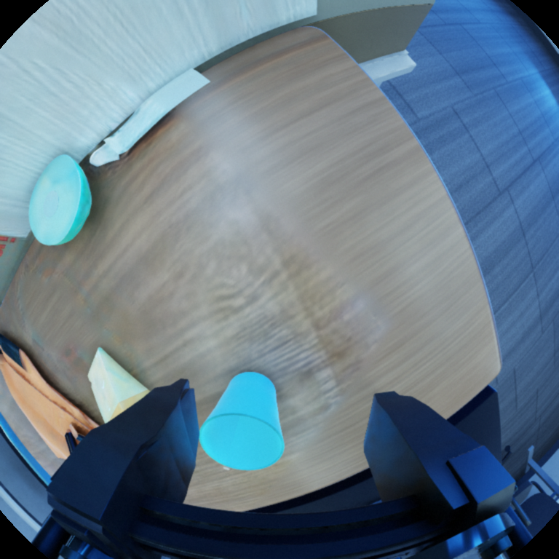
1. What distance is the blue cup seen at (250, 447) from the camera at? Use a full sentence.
The distance from the camera to the blue cup seen at (250, 447) is 4.8 inches.
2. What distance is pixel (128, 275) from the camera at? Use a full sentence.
The distance from the camera to pixel (128, 275) is 5.8 inches.
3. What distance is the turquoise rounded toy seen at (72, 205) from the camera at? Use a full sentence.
The distance from the camera to the turquoise rounded toy seen at (72, 205) is 4.4 inches.
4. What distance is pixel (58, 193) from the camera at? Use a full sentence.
The distance from the camera to pixel (58, 193) is 4.3 inches.
